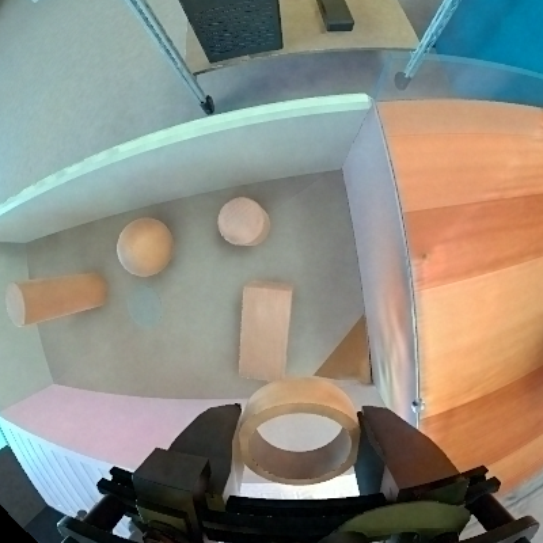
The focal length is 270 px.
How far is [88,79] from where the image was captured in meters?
0.665

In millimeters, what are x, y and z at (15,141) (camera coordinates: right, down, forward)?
(-1156, -512, 729)

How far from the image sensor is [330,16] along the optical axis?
0.376 m

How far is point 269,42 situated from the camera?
39.9 cm

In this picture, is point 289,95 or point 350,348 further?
point 289,95

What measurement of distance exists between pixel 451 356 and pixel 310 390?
2.50 inches

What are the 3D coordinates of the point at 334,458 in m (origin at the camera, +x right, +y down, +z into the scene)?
(0.020, 0.067, 0.080)

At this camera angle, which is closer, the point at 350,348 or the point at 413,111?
the point at 413,111

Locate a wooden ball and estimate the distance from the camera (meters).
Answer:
[135,253], 0.159 meters

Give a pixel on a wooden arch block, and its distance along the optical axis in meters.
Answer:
[265,316], 0.163 meters

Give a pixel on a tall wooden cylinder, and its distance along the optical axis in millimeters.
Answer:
(59, 295), 151 millimeters

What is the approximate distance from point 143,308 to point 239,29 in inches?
19.16

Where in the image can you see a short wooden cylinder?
(243, 228)

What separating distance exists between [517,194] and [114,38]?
1.240 meters

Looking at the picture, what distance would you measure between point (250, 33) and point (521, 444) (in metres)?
0.644

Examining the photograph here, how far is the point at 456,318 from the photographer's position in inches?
3.58

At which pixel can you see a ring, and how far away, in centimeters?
[316,463], 8.3 centimeters

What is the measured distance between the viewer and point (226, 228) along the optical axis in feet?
0.530

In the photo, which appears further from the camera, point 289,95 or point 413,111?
point 289,95

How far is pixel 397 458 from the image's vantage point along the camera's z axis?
5.1cm

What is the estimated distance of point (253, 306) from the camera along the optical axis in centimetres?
16.3

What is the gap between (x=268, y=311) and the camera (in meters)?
0.162
